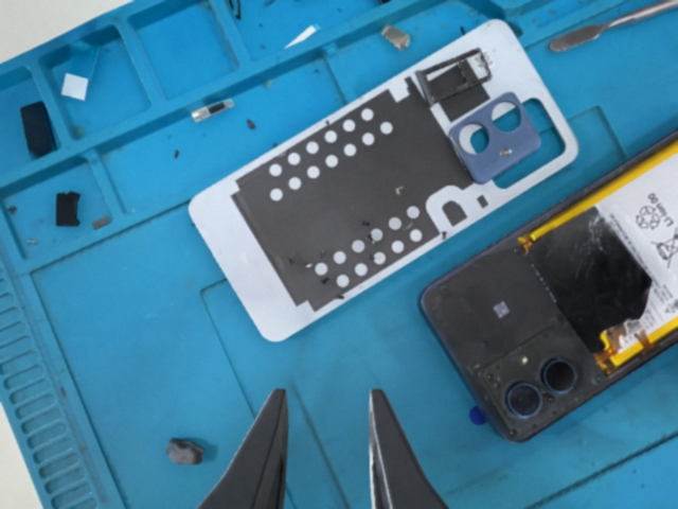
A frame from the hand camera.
Q1. depth of the black open phone located at x=613, y=275
A1. The depth is 19.4 cm.

Q2. If you stretched a string from the sim tray located at x=425, y=87 straight to the small black bracket located at x=66, y=202, how long would it be?
A2. That's roughly 16.1 cm.

Q3. Tell me the distance from the viewpoint to the steel double ended spudger located at x=560, y=41.
A3. Approximately 21.5 cm.

Q4. Has the small black bracket located at x=66, y=202 got more than 13 cm of space between it and the camera? Write 1 for yes and 0 for no.
A4. 1

Q5. Looking at this photo, what's the depth of the sim tray located at x=425, y=87?
A5. Around 20.7 cm.

Q6. The point at x=422, y=215 or the point at x=415, y=501: which one is nearer the camera?
A6. The point at x=415, y=501 is the nearer one.

